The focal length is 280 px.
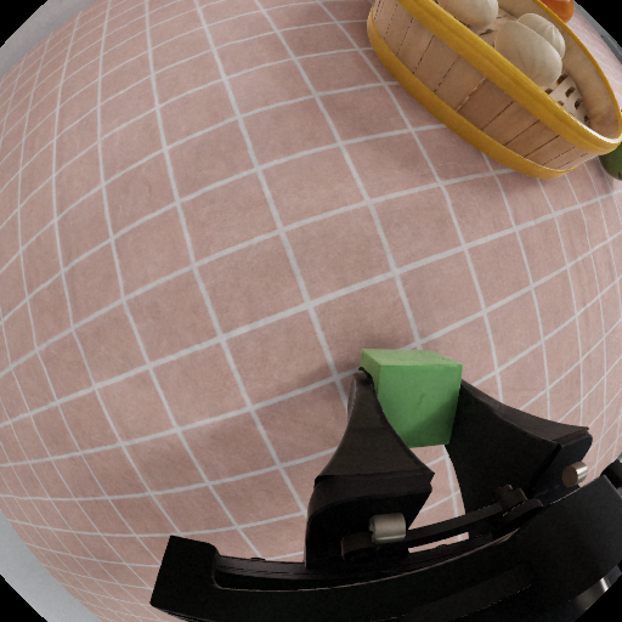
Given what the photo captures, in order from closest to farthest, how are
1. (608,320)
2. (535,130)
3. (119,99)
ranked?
1. (535,130)
2. (119,99)
3. (608,320)

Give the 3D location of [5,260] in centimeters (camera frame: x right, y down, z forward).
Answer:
(-24.5, -4.0, 12.6)

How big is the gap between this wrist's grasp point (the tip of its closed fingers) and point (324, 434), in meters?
0.052

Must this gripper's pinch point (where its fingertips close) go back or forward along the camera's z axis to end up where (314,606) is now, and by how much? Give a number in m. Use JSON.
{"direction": "back", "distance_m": 0.089}

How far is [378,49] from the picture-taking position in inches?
5.08

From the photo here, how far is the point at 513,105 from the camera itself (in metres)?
0.092

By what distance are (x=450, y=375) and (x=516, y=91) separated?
144 millimetres

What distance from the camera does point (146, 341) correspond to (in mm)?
135

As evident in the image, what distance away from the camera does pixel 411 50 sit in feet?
0.352

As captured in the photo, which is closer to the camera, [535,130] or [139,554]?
[535,130]

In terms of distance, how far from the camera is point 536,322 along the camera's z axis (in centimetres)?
14.6

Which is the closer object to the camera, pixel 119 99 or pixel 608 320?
pixel 119 99

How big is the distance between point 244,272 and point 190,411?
0.081 m

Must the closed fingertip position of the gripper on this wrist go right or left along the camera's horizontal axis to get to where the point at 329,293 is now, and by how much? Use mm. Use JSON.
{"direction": "left", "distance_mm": 30}

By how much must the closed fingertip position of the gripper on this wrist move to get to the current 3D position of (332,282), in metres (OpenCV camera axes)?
(-0.029, -0.048, 0.023)

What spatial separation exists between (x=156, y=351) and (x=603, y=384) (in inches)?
14.30

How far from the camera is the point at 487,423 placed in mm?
75

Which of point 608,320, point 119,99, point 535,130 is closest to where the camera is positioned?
point 535,130

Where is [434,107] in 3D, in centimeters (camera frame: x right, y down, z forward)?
(7.7, -12.7, 13.1)

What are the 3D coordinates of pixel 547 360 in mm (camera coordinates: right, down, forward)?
(168, 35, 148)

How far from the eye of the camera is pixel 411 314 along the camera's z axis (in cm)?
14.1

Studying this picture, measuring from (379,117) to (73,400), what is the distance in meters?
0.266

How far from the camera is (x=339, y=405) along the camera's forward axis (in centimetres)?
14.1

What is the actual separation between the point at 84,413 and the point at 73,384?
2.0cm

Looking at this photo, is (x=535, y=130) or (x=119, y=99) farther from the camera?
(x=119, y=99)

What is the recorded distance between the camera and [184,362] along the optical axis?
5.38 inches

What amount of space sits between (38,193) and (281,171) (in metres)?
0.190
